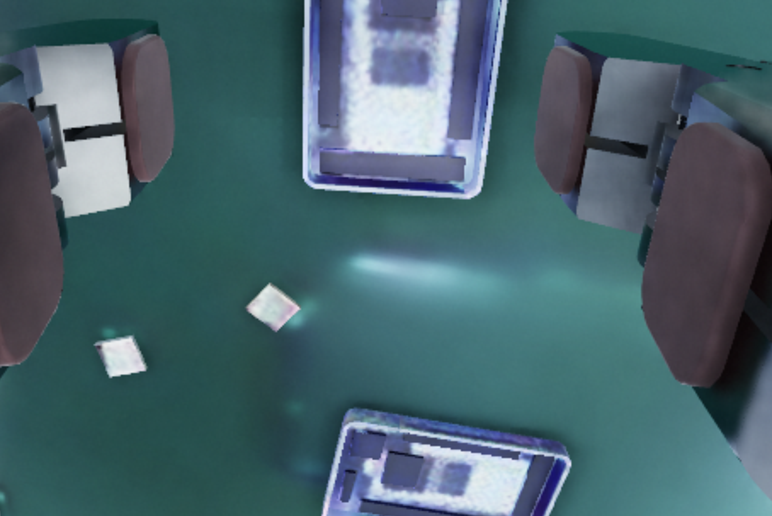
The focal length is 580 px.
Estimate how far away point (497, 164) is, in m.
0.21
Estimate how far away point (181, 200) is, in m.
0.22
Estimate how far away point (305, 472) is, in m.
0.27
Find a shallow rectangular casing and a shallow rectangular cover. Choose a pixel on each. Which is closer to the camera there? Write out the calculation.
Shallow rectangular casing: pixel (466, 482), depth ≈ 26.5 cm
Shallow rectangular cover: pixel (419, 28), depth ≈ 19.2 cm
Depths: 19.2 < 26.5
Closer: shallow rectangular cover
